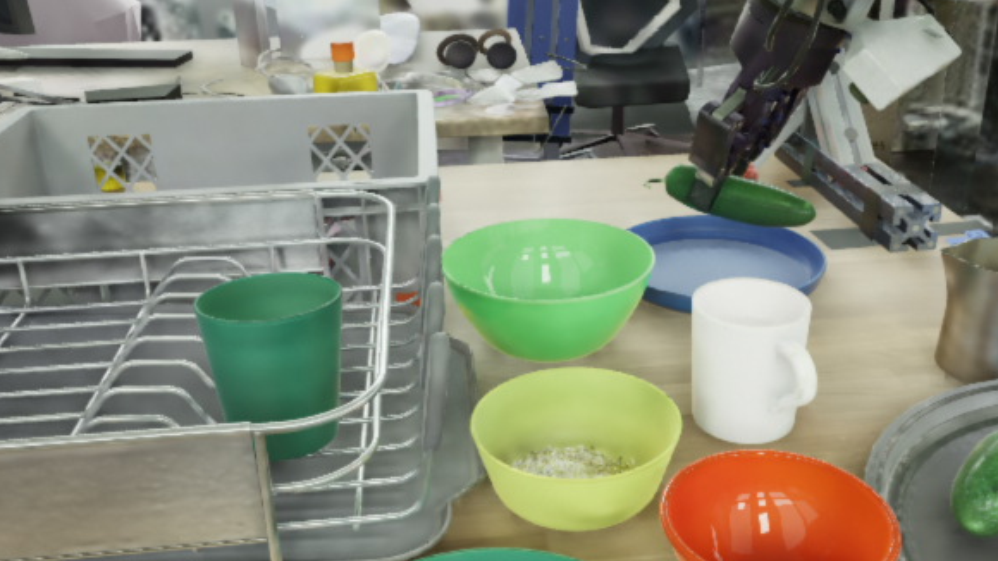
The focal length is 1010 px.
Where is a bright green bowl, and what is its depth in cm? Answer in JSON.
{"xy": [554, 312], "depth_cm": 67.3}
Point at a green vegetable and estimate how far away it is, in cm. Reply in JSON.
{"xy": [730, 202], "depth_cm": 79.0}
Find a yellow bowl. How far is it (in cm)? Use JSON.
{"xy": [554, 417], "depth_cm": 62.6}
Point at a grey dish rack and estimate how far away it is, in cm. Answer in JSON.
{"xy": [107, 510], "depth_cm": 44.7}
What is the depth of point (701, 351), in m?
0.621
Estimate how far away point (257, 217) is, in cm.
72.8
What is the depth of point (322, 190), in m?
0.731
